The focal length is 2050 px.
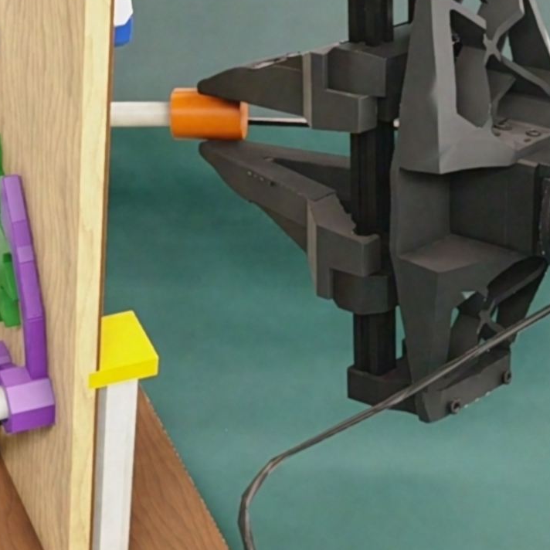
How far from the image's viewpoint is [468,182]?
619mm

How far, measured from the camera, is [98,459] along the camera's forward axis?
627mm

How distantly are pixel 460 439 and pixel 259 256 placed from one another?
124 millimetres

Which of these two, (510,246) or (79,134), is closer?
(79,134)

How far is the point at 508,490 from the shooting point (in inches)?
29.20

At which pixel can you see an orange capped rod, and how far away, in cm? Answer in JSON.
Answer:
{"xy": [199, 111], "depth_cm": 68.6}

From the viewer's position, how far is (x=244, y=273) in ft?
2.70

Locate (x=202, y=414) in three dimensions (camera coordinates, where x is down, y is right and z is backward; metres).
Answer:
(0.052, -0.027, -0.758)

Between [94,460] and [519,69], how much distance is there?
0.17 m

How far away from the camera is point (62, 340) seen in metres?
0.60

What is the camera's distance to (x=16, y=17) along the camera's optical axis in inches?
22.62

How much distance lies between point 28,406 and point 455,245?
0.14 meters

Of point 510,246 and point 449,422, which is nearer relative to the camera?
point 510,246

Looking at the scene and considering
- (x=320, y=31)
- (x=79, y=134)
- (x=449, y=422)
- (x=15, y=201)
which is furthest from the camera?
(x=320, y=31)

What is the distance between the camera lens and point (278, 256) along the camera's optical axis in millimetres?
832

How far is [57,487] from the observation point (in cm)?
63.9

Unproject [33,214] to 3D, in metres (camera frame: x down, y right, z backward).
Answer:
(-0.018, -0.071, -0.600)

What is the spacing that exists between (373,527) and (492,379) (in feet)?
0.29
